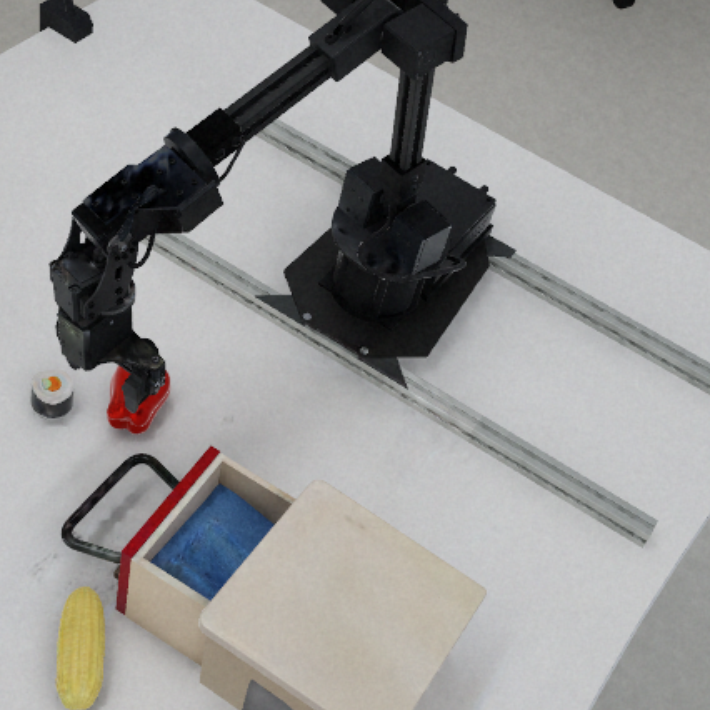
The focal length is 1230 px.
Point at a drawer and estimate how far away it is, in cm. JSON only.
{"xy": [170, 600], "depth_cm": 89.1}
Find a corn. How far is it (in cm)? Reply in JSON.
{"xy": [85, 625], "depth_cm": 90.0}
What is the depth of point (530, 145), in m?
2.584
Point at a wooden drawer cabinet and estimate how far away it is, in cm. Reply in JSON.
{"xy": [365, 619], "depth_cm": 87.1}
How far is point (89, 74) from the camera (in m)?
1.361
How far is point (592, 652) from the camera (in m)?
1.008
